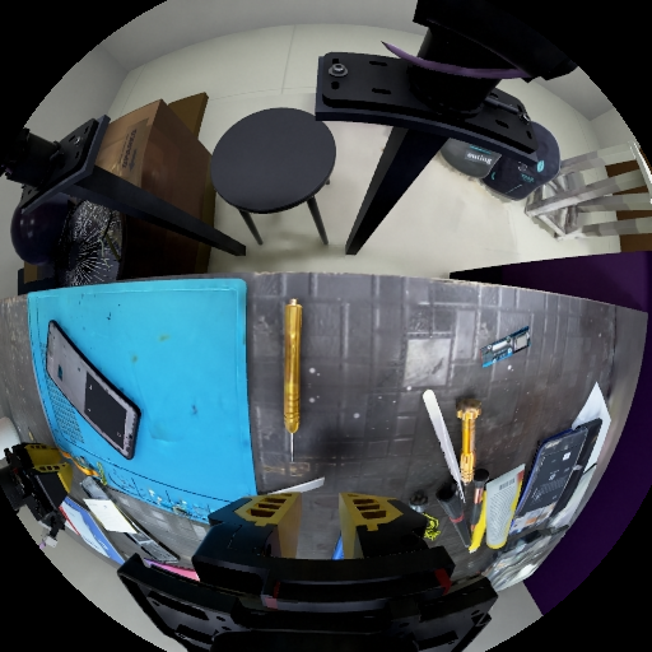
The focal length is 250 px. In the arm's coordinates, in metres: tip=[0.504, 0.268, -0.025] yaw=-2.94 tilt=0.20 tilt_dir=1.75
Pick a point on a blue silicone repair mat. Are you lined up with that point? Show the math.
Blue silicone repair mat: at (176, 329)
Where the gripper would land: (322, 451)
Gap right in the image ≈ -0.105 m
Gap up in the image ≈ 0.093 m
Image right, in the arm's axes = (cos(yaw), sin(yaw)) = (cos(-2.94), sin(-2.94)) = (-0.980, -0.200)
Image up, in the arm's axes = (-sin(yaw), cos(yaw)) = (0.200, -0.980)
Move = gap right · image right + gap up · image up = -0.105 · (-0.980, -0.200) + 0.093 · (0.200, -0.980) = (0.121, -0.070) m
Goal = tip + move = (0.504, 0.268) + (0.121, -0.070) = (0.625, 0.198) m
Length of the move = √(0.121² + (-0.070)²) = 0.140 m
Lined up (within 0.02 m)? 0.140 ≥ 0.02, so no
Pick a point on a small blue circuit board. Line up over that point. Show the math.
Small blue circuit board: at (518, 343)
Where the gripper would land: (322, 451)
Gap right in the image ≈ 0.154 m
Gap up in the image ≈ 0.082 m
Image right, in the arm's axes = (cos(yaw), sin(yaw)) = (cos(-2.94), sin(-2.94)) = (-0.980, -0.200)
Image up, in the arm's axes = (-sin(yaw), cos(yaw)) = (0.200, -0.980)
Move = gap right · image right + gap up · image up = 0.154 · (-0.980, -0.200) + 0.082 · (0.200, -0.980) = (-0.135, -0.111) m
Goal = tip + move = (0.504, 0.268) + (-0.135, -0.111) = (0.369, 0.157) m
Length of the move = √((-0.135)² + (-0.111)²) = 0.175 m
Lined up to begin with (within 0.02 m)? 0.175 ≥ 0.02, so no
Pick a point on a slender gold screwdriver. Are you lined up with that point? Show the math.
Slender gold screwdriver: at (294, 326)
Where the gripper would land: (322, 451)
Gap right in the image ≈ -0.016 m
Gap up in the image ≈ 0.096 m
Image right, in the arm's axes = (cos(yaw), sin(yaw)) = (cos(-2.94), sin(-2.94)) = (-0.980, -0.200)
Image up, in the arm's axes = (-sin(yaw), cos(yaw)) = (0.200, -0.980)
Move = gap right · image right + gap up · image up = -0.016 · (-0.980, -0.200) + 0.096 · (0.200, -0.980) = (0.035, -0.091) m
Goal = tip + move = (0.504, 0.268) + (0.035, -0.091) = (0.539, 0.177) m
Length of the move = √(0.035² + (-0.091)²) = 0.097 m
Lined up (within 0.02 m)? 0.097 ≥ 0.02, so no
